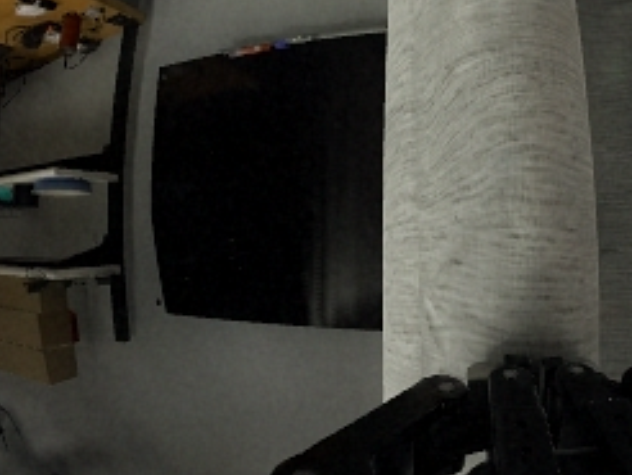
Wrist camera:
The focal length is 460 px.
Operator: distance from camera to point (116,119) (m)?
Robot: 1.611 m.
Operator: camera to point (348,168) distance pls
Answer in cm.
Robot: The depth is 133.0 cm.
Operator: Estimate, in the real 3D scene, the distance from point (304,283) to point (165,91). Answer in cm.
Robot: That's roughly 89.9 cm.
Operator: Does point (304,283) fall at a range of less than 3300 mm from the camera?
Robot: Yes.
